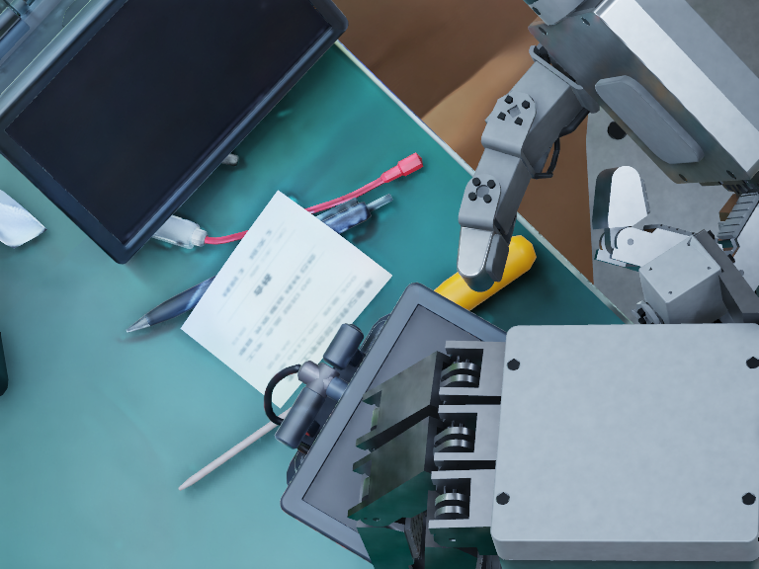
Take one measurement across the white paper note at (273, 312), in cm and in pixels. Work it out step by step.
Physical size ≈ 8.4 cm
Endpoints: (231, 368), (335, 232)
Size in pixels = √((335 − 231)² + (368 − 232)²) = 171 px
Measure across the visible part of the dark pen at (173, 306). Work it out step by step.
Physical size ≈ 4.5 cm
Endpoints: (126, 331), (206, 290)
Size in pixels = √((206 − 126)² + (331 − 290)²) = 90 px
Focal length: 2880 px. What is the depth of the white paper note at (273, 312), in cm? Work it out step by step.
Distance from the camera = focal length × physical size / size in pixels = 2880 × 8.4 / 171 = 141.5 cm
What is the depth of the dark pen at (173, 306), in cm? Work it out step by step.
Distance from the camera = focal length × physical size / size in pixels = 2880 × 4.5 / 90 = 144.0 cm
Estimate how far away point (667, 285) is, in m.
1.132
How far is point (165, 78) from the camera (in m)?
1.364
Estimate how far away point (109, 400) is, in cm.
142.6
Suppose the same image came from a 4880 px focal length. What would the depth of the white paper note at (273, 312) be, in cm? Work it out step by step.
Distance from the camera = focal length × physical size / size in pixels = 4880 × 8.4 / 171 = 239.7 cm
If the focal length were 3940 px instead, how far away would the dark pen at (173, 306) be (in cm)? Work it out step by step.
Distance from the camera = focal length × physical size / size in pixels = 3940 × 4.5 / 90 = 197.0 cm
